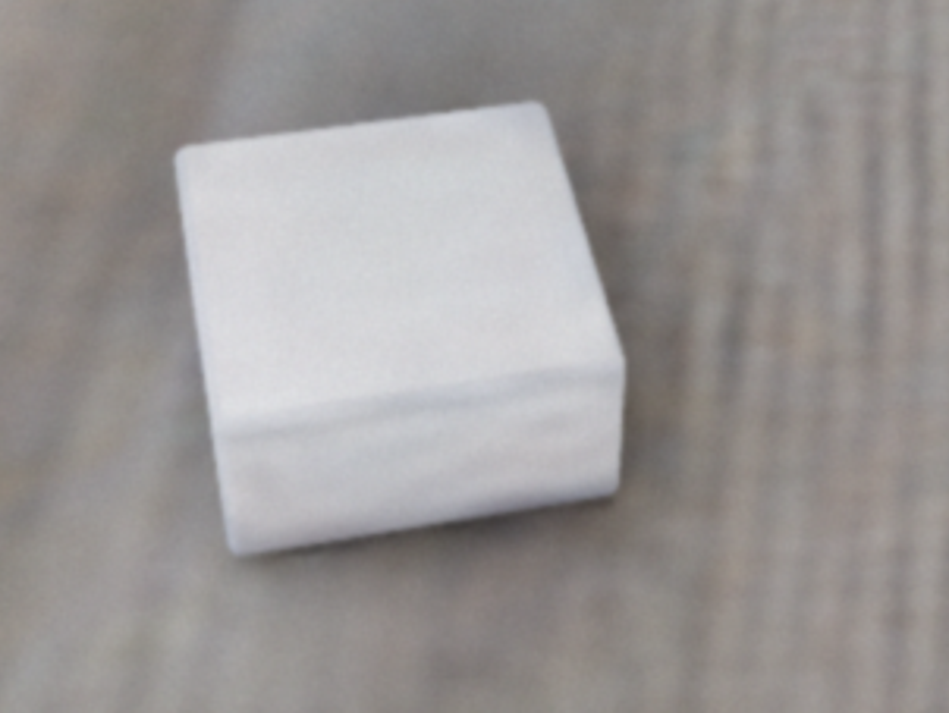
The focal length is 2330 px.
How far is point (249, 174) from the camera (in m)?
0.179
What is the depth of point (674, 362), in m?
0.189
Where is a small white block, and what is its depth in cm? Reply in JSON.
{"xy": [482, 369], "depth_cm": 16.6}
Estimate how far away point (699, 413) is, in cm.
18.5
